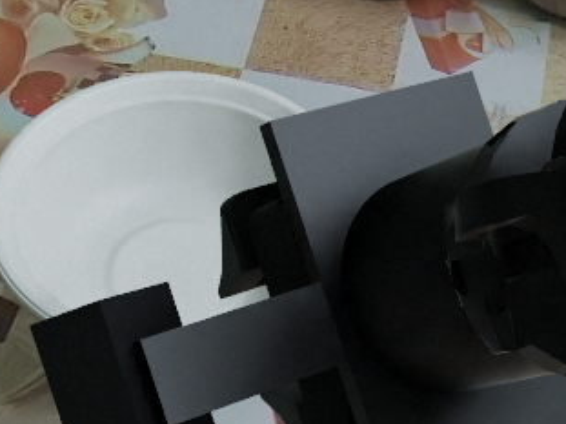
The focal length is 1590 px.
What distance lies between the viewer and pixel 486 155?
34.4cm

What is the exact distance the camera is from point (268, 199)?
42.2 cm

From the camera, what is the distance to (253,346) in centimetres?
36.2

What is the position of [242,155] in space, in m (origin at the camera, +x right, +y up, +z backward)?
(-0.016, 0.022, -0.639)

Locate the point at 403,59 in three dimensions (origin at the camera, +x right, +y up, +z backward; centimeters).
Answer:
(5.3, 6.8, -70.8)

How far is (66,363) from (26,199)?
25.2 cm

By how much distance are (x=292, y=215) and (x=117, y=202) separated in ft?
0.834

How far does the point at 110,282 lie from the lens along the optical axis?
0.616 m

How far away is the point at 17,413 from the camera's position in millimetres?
579

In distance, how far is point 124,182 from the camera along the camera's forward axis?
0.642 m

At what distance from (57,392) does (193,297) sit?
25.2cm

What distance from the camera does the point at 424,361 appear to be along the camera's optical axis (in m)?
0.378

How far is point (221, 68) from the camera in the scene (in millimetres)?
699

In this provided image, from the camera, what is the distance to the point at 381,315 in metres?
0.380

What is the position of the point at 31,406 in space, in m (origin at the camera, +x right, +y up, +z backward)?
(-0.091, -0.070, -0.581)
